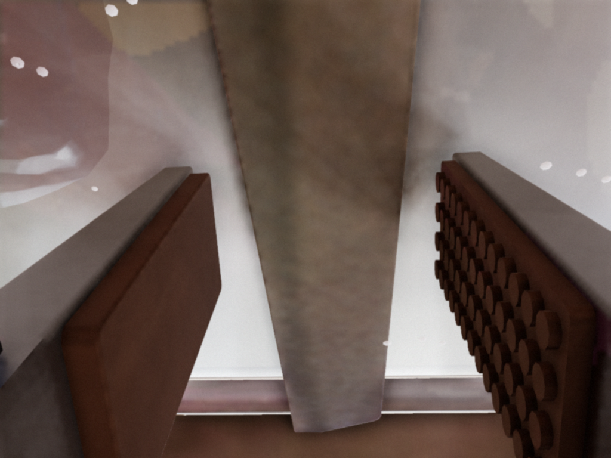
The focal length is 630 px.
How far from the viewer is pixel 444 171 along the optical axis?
0.095 meters

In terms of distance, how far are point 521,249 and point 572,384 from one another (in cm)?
1.5

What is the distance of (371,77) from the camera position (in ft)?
0.291

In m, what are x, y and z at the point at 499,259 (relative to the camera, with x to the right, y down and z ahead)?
(0.019, 0.003, 0.063)

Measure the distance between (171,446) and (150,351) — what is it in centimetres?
12.0

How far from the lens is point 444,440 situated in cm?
17.1

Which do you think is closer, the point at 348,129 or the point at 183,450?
the point at 348,129

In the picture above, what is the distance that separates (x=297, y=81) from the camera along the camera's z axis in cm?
8.9

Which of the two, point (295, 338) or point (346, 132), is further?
point (295, 338)

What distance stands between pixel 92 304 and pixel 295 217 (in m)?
0.059

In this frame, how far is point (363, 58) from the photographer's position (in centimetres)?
8.7

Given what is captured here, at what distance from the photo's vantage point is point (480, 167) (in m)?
0.088

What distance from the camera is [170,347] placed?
7.0cm

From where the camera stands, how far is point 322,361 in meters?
0.145

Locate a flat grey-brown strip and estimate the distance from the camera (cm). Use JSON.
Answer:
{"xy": [326, 148], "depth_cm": 9.8}

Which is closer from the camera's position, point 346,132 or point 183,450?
point 346,132

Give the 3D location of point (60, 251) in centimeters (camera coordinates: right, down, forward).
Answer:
(-2.5, 0.2, 6.4)
